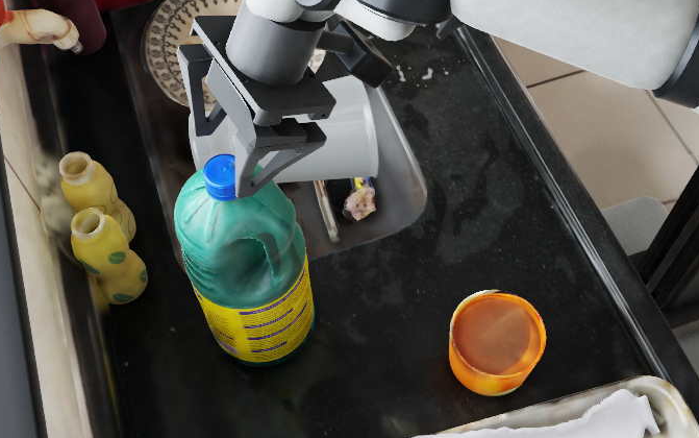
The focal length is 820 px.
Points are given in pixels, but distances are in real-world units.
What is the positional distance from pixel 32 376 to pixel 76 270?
31.9 centimetres

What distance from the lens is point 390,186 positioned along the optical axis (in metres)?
1.13

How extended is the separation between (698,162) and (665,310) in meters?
0.66

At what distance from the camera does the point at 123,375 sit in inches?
33.52

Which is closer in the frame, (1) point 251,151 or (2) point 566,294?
(1) point 251,151

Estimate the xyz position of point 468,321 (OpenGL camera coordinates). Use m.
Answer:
(0.118, -0.102, -0.818)

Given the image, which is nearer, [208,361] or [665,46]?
[665,46]

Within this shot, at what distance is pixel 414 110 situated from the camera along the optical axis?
1.03 meters

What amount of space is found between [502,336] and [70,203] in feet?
1.53

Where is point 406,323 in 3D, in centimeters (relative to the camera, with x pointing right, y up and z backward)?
(6.2, -11.3, -88.1)

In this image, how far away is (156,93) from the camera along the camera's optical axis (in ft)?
4.09

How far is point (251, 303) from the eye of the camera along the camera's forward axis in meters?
0.72

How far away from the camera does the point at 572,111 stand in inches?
82.47

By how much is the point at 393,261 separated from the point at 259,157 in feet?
1.29

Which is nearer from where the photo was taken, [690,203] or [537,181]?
[537,181]

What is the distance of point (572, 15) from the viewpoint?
1.377ft

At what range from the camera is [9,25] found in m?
0.86
